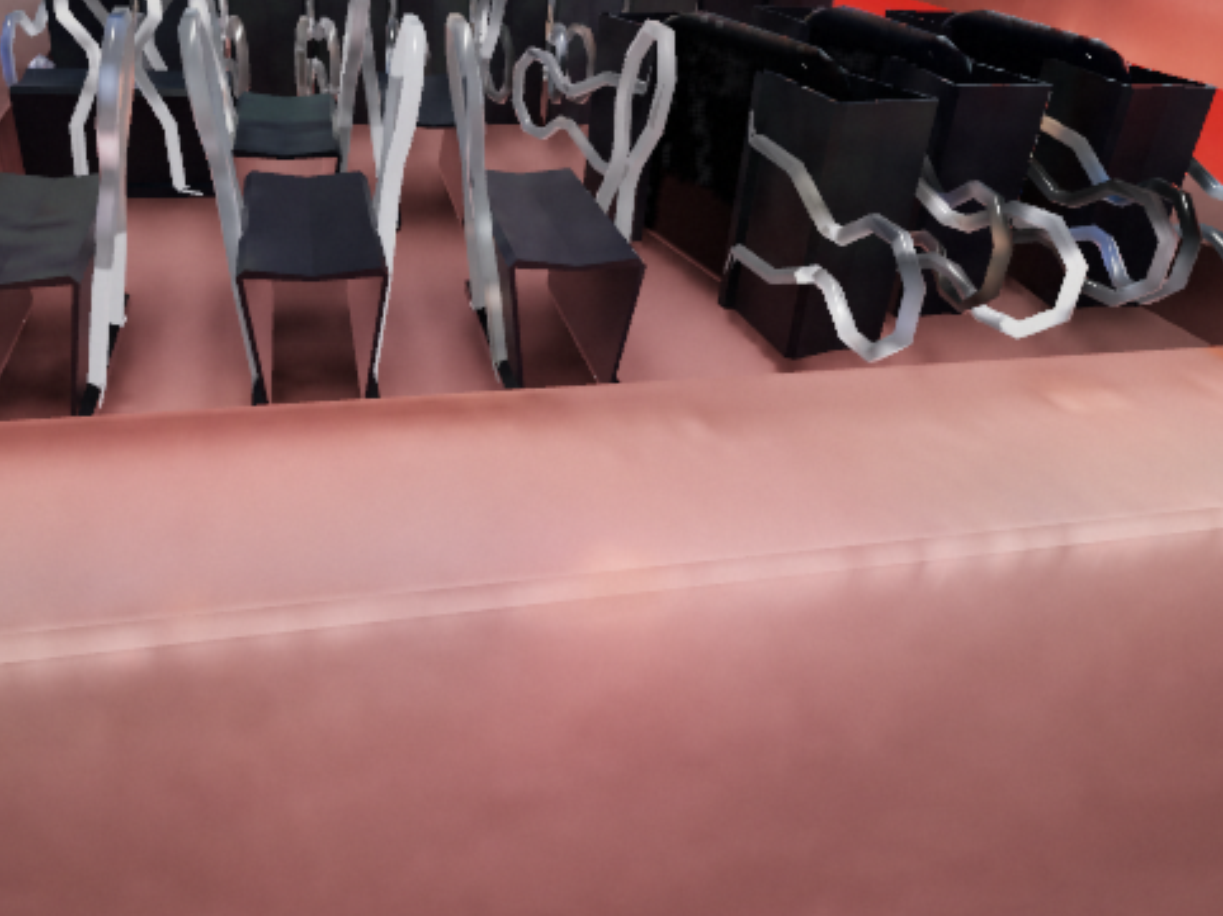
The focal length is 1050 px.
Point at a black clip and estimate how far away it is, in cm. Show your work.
Pixel: (803, 277)
Endpoints: (838, 349), (882, 82)
Size in the image = √((882 - 838)² + (349 - 82)²) = 271 px
Real size ≈ 3.3 cm
Distance = focal length · real size / size in the image = 1050 · 3.3 / 271 = 12.8 cm
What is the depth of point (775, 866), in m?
0.094
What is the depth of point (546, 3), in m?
0.216
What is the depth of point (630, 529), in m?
0.079
